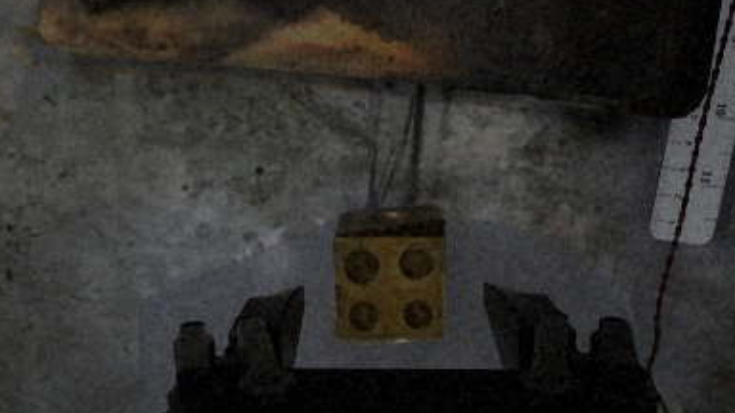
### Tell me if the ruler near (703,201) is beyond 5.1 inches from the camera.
yes

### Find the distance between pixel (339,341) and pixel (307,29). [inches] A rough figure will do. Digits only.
4

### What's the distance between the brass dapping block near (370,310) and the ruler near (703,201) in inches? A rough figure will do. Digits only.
5

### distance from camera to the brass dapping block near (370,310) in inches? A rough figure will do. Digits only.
9

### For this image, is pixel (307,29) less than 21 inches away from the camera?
yes

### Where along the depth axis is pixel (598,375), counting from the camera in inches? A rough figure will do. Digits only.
7

